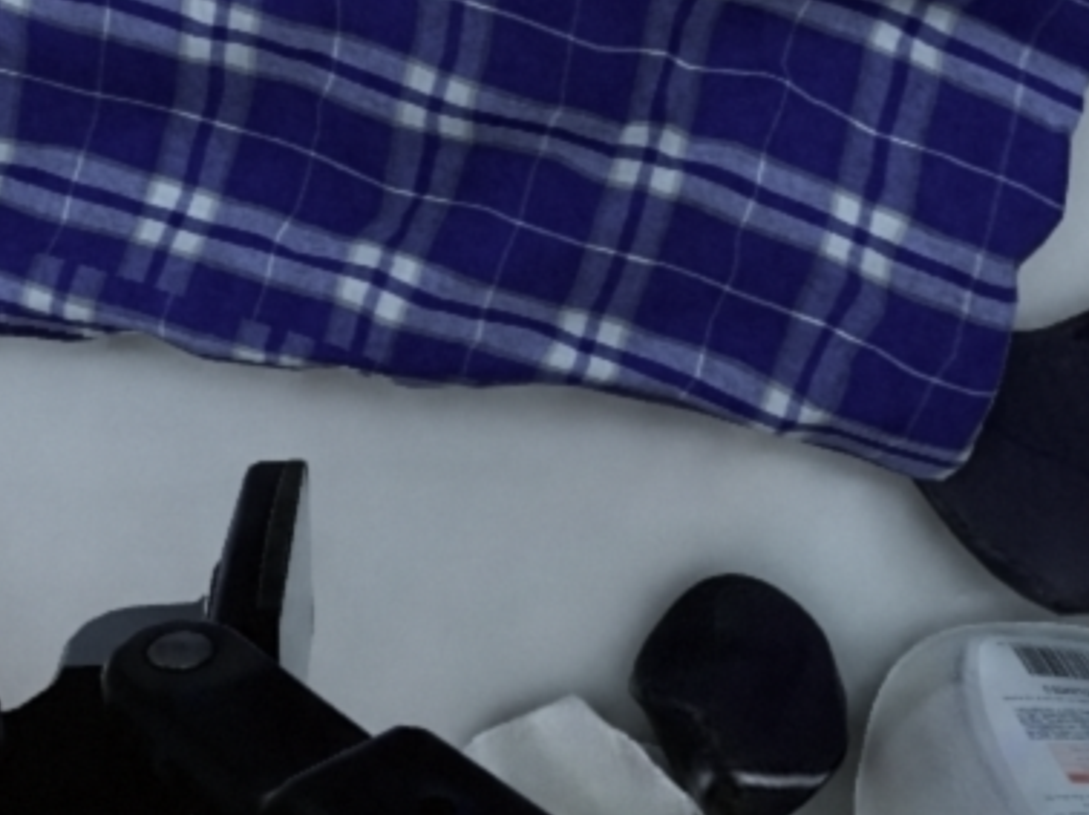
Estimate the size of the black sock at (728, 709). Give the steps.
Real size ≈ 7.0 cm
Endpoints: (665, 758), (826, 637)
Size in pixels = √((826 − 665)² + (758 − 637)²) = 201 px
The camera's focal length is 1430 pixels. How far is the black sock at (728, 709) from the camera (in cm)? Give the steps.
Depth = focal length × real size / size in pixels = 1430 × 7.0 / 201 = 49.8 cm
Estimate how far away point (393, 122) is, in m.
0.451
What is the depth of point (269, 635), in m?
0.117
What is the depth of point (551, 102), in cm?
44.5
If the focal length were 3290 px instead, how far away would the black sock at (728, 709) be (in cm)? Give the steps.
Depth = focal length × real size / size in pixels = 3290 × 7.0 / 201 = 114.6 cm
